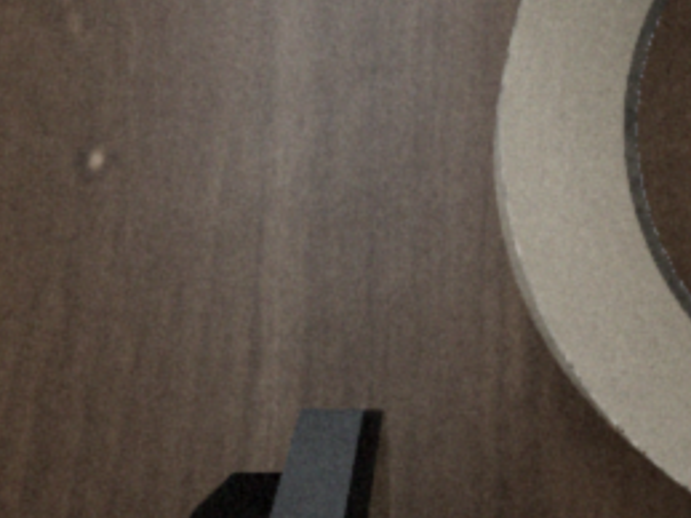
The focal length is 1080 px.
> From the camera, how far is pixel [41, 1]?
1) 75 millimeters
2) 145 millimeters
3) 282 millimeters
3) 282 millimeters
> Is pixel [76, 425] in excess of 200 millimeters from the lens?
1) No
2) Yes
2) Yes
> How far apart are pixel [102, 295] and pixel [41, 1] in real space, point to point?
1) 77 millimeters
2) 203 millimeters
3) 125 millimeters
1) 77 millimeters
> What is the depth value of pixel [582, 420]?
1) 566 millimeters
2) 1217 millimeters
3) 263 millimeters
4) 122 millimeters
3) 263 millimeters
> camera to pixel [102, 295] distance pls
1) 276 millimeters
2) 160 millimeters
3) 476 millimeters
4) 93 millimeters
1) 276 millimeters
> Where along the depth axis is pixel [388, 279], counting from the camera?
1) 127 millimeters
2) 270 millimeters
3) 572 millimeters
2) 270 millimeters
